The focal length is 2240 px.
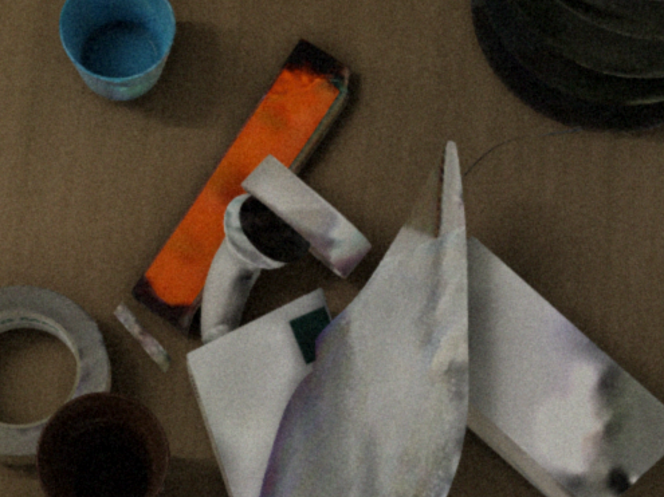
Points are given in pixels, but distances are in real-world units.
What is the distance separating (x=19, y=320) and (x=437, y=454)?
0.989ft

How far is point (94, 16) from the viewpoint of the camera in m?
1.55

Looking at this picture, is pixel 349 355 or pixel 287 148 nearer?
pixel 349 355

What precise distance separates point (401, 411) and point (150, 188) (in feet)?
0.84

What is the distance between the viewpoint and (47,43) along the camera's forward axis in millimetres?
1574

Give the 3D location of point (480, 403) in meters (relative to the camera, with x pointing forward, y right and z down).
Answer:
(1.461, 0.097, 0.101)

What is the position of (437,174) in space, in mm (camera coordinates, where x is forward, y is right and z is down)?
(1469, 69, -48)

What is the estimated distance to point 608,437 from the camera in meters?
1.46

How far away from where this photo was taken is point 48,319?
1.48 m

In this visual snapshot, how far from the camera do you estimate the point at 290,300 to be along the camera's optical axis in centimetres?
154.4

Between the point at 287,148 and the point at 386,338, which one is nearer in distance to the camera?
the point at 386,338

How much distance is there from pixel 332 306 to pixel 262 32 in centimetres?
20.3

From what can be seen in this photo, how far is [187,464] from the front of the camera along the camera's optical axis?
1.52 meters

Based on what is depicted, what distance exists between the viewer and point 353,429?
144.4 cm

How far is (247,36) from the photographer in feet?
5.19

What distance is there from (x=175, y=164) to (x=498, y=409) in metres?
0.29
